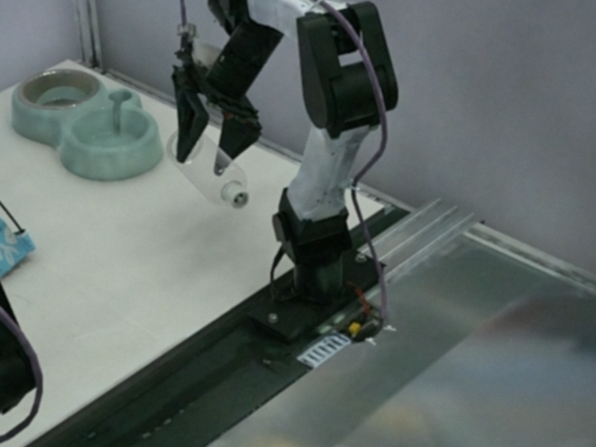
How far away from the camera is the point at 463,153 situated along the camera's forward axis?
6.722 ft

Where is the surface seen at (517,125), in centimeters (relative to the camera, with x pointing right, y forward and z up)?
(29.7, 195.6, 13.3)

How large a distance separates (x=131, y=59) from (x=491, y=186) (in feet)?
2.491

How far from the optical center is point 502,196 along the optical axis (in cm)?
203.3

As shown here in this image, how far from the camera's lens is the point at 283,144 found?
2314 mm

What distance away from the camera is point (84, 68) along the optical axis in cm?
247.3

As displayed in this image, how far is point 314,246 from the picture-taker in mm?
1852

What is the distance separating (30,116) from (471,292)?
0.780 m

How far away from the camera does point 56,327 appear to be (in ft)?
6.173

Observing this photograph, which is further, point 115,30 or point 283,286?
point 115,30

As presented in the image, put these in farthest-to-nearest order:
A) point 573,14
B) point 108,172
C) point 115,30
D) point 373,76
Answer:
point 115,30 > point 108,172 > point 573,14 > point 373,76

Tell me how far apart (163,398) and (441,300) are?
1.316 feet

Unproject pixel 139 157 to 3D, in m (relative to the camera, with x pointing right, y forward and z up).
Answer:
(-0.240, 2.174, 0.100)

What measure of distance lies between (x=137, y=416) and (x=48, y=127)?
673 mm

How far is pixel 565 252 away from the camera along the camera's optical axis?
1.998 m

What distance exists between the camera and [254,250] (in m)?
2.017
